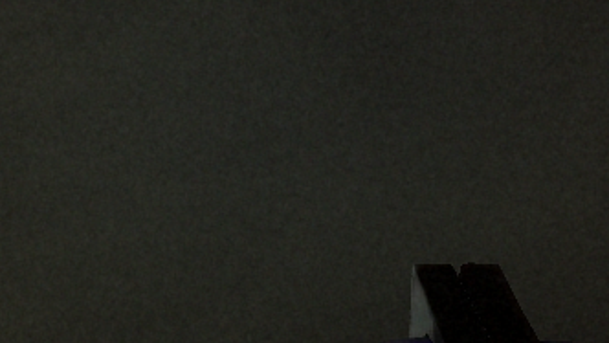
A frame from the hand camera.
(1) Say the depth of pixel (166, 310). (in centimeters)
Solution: From the lens, pixel (166, 310) is about 22.5 centimeters away.
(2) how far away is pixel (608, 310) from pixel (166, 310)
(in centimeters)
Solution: The actual distance between pixel (166, 310) and pixel (608, 310) is close to 12.4 centimeters.
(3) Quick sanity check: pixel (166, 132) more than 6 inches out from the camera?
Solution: yes
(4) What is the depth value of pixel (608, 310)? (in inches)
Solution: Pixel (608, 310) sits 9.7 inches from the camera.
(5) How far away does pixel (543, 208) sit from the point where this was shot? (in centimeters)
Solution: Relative to the camera, pixel (543, 208) sits at a depth of 23.2 centimeters.
